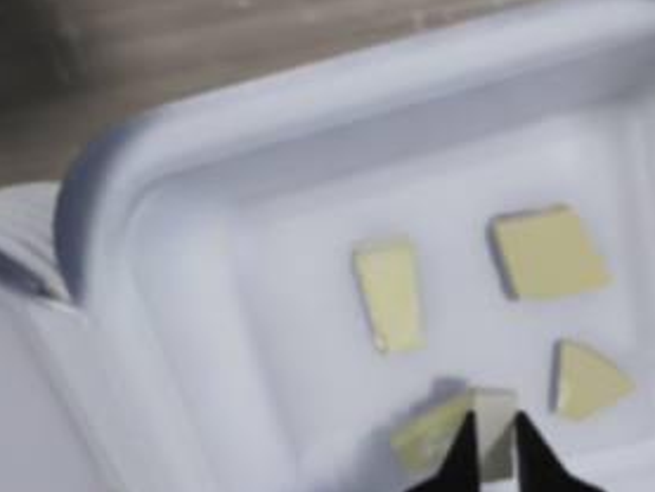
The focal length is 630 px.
For this image, determine the depth of the pale yellow chunk at column 585, row 389. I need it in mm.
Answer: 168
For this image, determine the depth of the point at column 559, row 318. I need it in mm.
Answer: 172
For this image, determine the depth of the point at column 261, row 296. I need it in mm.
Answer: 178
For this image, determine the depth of the point at column 315, row 282. I need it in mm.
Answer: 177
For this image, determine the depth of the point at column 244, row 318. I need it in mm.
Answer: 174
For this image, determine the depth of the point at column 467, row 128. I need it in mm.
Answer: 153
From this vantage point, how far off is the point at column 157, row 249 (mm)?
Answer: 151
